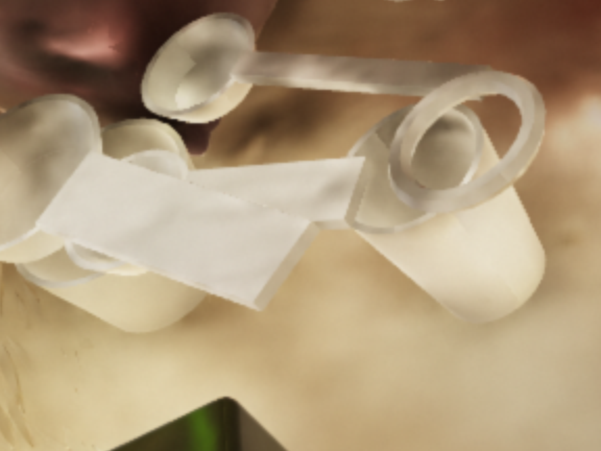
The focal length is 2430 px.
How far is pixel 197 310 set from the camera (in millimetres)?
489

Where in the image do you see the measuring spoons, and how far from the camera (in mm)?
(57, 205), 463 mm

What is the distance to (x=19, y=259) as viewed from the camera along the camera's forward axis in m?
0.476

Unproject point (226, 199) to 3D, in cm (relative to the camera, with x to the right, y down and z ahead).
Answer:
(-1.3, -0.5, 43.7)

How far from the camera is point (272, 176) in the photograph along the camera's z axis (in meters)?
0.438

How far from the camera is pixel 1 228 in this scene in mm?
489

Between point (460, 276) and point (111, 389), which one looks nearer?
point (460, 276)

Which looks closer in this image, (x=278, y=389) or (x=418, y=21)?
(x=278, y=389)

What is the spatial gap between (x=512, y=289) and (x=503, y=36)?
7.2 cm

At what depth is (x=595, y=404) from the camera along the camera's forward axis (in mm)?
420

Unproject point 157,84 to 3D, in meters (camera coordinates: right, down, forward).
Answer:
(-0.028, -0.028, 0.480)

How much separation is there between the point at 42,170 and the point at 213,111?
45 mm

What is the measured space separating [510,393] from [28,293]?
0.419ft

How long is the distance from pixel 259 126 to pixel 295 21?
0.096ft

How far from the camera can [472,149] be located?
440mm

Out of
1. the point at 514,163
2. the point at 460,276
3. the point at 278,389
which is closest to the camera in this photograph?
the point at 514,163

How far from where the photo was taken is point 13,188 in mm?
495

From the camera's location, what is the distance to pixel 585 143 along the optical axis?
18.14 inches
